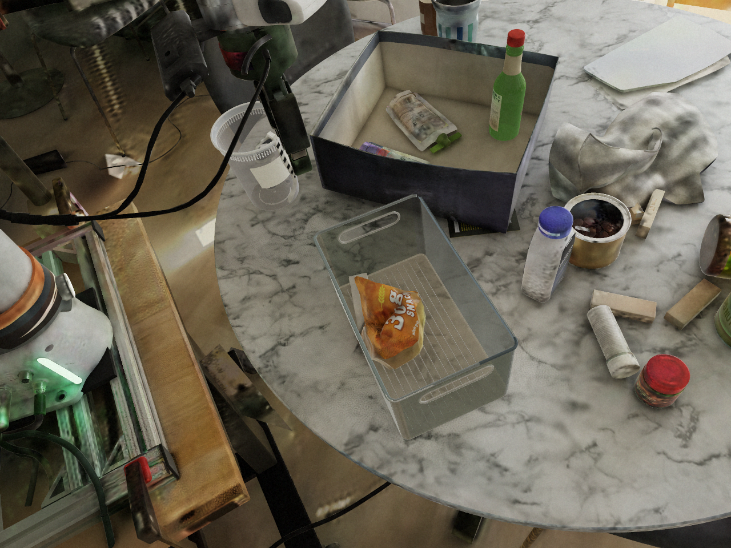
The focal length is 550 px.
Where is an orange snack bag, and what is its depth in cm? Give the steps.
Location: (385, 321)
Endpoints: (388, 285), (397, 368)
Span in the image = sqrt((397 - 388)**2 + (368 - 285)**2) = 83 px
Real span ~ 10.3 cm
Depth = focal length * real span / span in the image = 550 * 10.3 / 83 = 68.3 cm
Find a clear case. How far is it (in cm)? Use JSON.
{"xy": [416, 397], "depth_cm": 57.1}
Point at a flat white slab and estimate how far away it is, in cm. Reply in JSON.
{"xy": [688, 57], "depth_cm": 96.5}
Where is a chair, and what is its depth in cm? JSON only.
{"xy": [57, 29], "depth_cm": 198.2}
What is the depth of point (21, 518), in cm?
69.7
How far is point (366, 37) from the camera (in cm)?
117.0
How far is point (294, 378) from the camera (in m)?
0.73
